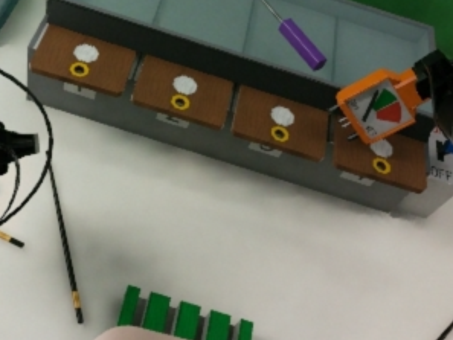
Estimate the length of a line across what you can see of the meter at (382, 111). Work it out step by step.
Physical span ≈ 7.7 cm
Endpoints: (364, 77), (394, 132)
Apparent span = √((394 - 364)² + (132 - 77)²) = 63 px
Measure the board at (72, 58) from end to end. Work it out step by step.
Physical span ≈ 12.0 cm
Endpoints: (38, 47), (129, 76)
Apparent span = √((129 - 38)² + (76 - 47)²) = 96 px
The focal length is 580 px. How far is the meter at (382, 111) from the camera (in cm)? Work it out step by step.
Depth = focal length × physical span / apparent span = 580 × 7.7 / 63 = 70.9 cm
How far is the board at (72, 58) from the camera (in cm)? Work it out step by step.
Depth = focal length × physical span / apparent span = 580 × 12.0 / 96 = 72.5 cm
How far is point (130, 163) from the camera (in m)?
0.801
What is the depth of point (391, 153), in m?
0.746
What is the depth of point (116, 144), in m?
0.816
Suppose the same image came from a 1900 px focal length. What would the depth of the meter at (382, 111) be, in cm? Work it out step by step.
Depth = focal length × physical span / apparent span = 1900 × 7.7 / 63 = 232.2 cm
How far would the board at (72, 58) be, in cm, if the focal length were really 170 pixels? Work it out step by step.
Depth = focal length × physical span / apparent span = 170 × 12.0 / 96 = 21.2 cm
